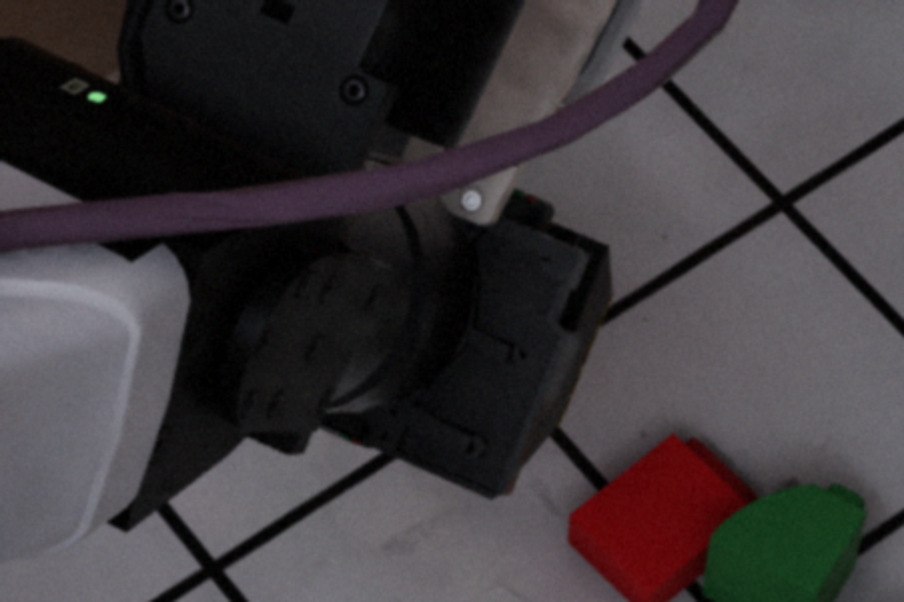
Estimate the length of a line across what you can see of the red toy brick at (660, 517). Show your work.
Actual span ≈ 4.5 cm
Edge pixels: (603, 577), (717, 459)
Apparent span = √((717 - 603)² + (577 - 459)²) = 164 px
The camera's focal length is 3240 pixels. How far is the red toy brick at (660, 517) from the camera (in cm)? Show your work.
Distance = focal length · actual span / apparent span = 3240 · 4.5 / 164 = 88.9 cm
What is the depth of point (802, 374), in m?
0.91
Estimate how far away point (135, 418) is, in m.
0.54
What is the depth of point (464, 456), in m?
0.74
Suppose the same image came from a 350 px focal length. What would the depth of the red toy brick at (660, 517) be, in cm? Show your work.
Distance = focal length · actual span / apparent span = 350 · 4.5 / 164 = 9.6 cm
